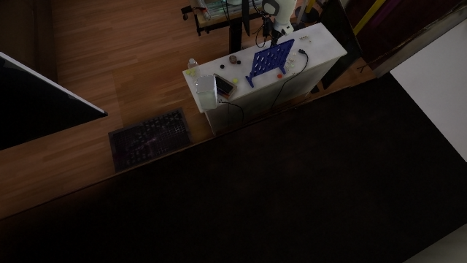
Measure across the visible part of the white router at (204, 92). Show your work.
Actual size ≈ 10.5 cm
Endpoints: (197, 93), (216, 91)
Size in pixels = √((216 - 197)² + (93 - 91)²) = 19 px
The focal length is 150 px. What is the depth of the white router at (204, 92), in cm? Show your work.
Depth = focal length × actual size / size in pixels = 150 × 10.5 / 19 = 82.9 cm
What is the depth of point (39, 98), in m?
0.47
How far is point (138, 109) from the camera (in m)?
1.67
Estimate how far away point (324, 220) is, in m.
1.38
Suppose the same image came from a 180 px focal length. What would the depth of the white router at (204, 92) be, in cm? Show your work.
Depth = focal length × actual size / size in pixels = 180 × 10.5 / 19 = 99.5 cm
